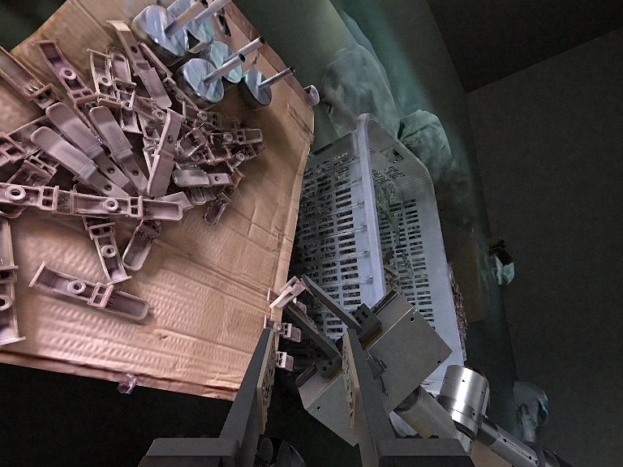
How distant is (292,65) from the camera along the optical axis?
1291mm

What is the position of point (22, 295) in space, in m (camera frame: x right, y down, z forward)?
(-0.233, 0.050, 0.252)

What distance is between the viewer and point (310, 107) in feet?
2.28

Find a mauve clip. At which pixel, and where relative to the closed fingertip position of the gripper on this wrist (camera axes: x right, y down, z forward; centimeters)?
(173, 129), offset (-15.4, -18.4, 17.5)

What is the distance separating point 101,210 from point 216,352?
0.665ft

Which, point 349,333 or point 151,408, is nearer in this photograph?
point 349,333

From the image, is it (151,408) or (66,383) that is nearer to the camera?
(66,383)

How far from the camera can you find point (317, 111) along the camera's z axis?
54.30 inches

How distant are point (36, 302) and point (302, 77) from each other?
1.31 metres

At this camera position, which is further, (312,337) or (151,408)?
(151,408)

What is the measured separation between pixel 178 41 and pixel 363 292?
0.61 metres

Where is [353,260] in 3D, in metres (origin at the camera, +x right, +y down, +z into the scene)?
(0.153, 0.099, 1.145)

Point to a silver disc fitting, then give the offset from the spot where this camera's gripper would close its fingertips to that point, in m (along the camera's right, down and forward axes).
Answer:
(208, 84), offset (-0.138, -0.268, 0.247)

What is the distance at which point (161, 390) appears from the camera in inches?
25.03

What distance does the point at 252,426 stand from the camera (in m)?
0.12

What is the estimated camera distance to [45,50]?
0.29 m

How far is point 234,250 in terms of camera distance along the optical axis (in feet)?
1.46

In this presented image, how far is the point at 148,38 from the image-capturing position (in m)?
0.36

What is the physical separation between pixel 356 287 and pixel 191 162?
77.1cm
